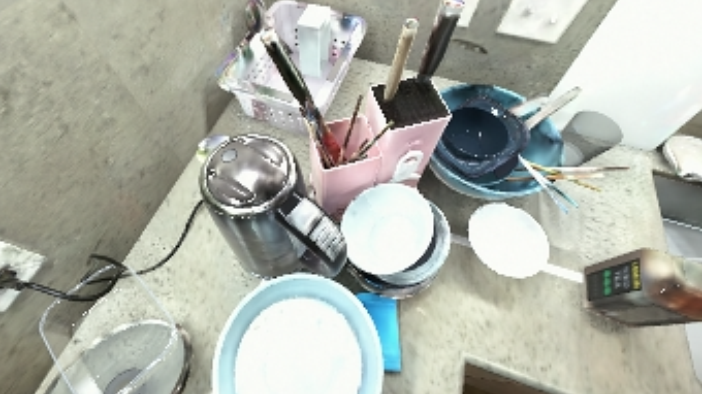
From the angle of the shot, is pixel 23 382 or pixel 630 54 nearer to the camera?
pixel 23 382

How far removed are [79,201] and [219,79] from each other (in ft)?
1.042

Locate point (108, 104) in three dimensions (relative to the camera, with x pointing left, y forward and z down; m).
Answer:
(0.347, 0.397, -0.135)

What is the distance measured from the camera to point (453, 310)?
1.822ft

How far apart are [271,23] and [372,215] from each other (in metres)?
0.512

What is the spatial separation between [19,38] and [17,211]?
19.6 centimetres

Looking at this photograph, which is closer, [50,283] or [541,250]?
[50,283]

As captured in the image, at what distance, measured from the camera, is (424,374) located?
0.510 m

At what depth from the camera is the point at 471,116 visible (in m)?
0.582

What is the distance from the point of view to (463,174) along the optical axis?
559 millimetres

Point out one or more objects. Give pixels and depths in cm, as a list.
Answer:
- electric kettle (250, 209): 34.2 cm
- white bowl (393, 223): 54.2 cm
- light blue bowl (232, 335): 43.5 cm
- brown bottle (672, 285): 45.2 cm
- white cutting board (667, 34): 56.9 cm
- clear tub (114, 331): 45.9 cm

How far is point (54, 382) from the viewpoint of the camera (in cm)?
41.0

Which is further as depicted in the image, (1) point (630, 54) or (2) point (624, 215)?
(2) point (624, 215)

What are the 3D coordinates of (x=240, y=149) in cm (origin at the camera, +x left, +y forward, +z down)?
(14.1, 36.9, -6.3)

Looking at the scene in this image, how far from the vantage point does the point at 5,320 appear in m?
0.361

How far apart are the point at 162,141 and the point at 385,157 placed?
0.402 m

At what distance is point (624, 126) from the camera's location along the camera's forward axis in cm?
71.2

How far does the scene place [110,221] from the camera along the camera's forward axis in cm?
47.2
